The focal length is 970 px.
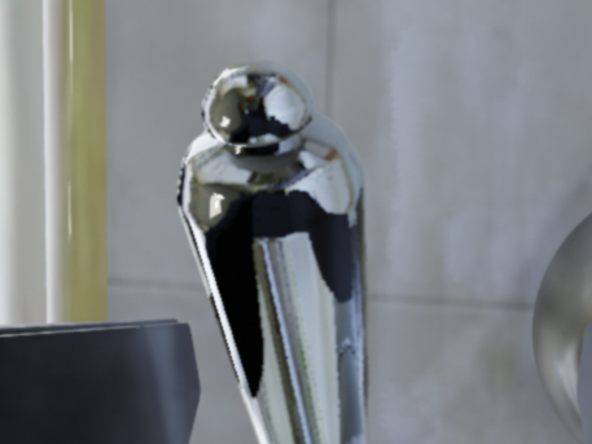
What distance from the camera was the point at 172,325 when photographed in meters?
0.107

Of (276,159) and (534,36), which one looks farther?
(534,36)

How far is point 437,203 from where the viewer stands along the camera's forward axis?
0.212 meters

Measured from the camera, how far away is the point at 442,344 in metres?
0.219

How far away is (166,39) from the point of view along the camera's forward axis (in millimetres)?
215

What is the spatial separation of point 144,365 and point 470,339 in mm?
132

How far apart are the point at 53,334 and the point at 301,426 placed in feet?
0.120

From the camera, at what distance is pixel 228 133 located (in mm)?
86

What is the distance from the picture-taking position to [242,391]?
106 mm

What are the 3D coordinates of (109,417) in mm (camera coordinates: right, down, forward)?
(-16, 17, 88)

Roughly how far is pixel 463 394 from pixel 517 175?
0.052 meters

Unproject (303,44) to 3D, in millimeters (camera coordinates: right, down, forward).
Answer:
(2, -38, 210)

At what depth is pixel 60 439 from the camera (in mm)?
78

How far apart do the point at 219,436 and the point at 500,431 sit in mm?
65

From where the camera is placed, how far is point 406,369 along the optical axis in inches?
8.72

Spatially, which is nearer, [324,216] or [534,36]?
[324,216]

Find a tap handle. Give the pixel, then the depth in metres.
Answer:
[299, 310], 0.093 metres
